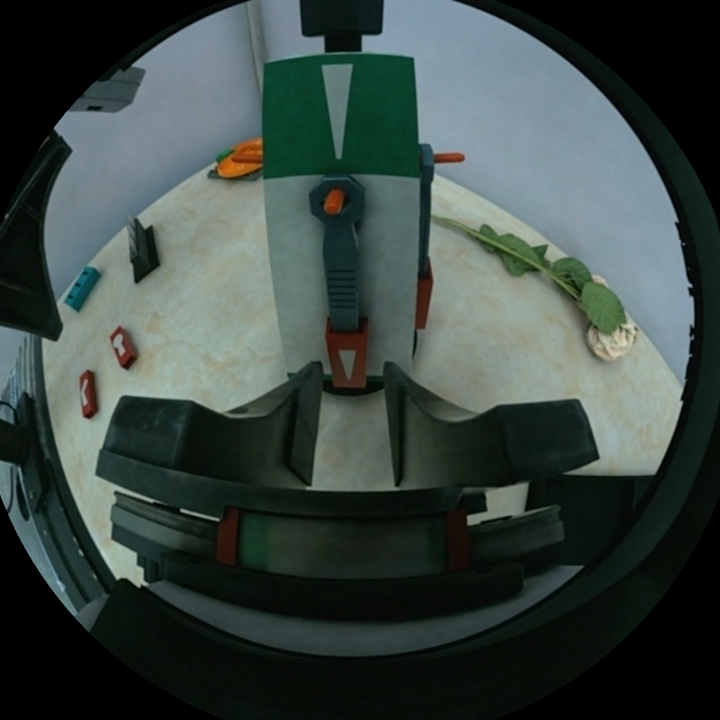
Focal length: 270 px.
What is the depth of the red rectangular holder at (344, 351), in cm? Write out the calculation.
Physical size ≈ 2.1 cm
Opposite edges: (327, 351), (367, 352)
Apparent size = √((367 − 327)² + (352 − 351)²) = 40 px
Depth = focal length × physical size ÷ apparent size = 270 × 2.1 ÷ 40 = 14.2 cm
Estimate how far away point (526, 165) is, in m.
0.243
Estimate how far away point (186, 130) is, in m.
0.324
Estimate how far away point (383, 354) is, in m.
0.162
